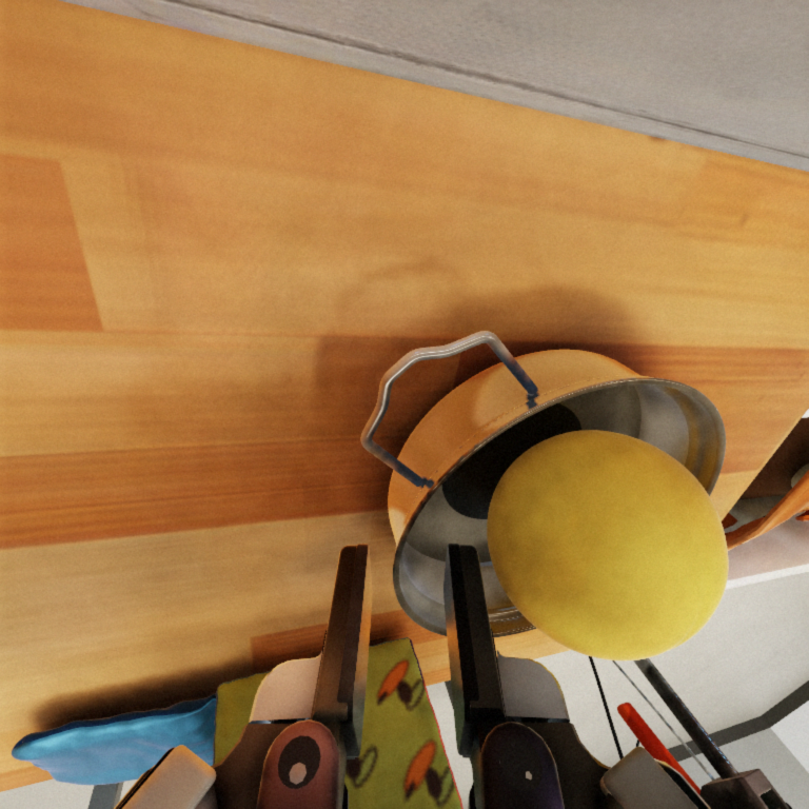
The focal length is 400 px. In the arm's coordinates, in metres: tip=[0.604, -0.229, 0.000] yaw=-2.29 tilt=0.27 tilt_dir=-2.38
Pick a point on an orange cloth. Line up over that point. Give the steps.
Orange cloth: pixel (769, 521)
Going straight down, the gripper lands at: (391, 519)
Error right in the picture ≈ 0.239 m
Error up in the picture ≈ -0.098 m
Picture right, in the arm's axes = (cos(yaw), sin(yaw)) = (cos(-2.29), sin(-2.29)) = (-0.659, -0.752)
Picture up, in the arm's axes = (-sin(yaw), cos(yaw)) = (0.752, -0.659)
Move = error right × picture right + error up × picture up = 0.239 × (-0.659, -0.752) + (-0.098) × (0.752, -0.659) = (-0.231, -0.115) m
New position = tip + move = (0.604, -0.229) + (-0.231, -0.115) = (0.373, -0.344) m
Distance to move = √((-0.231)² + (-0.115)²) = 0.258 m
Lined up before the move (within 0.02 m)? 0.258 ≥ 0.02, so no
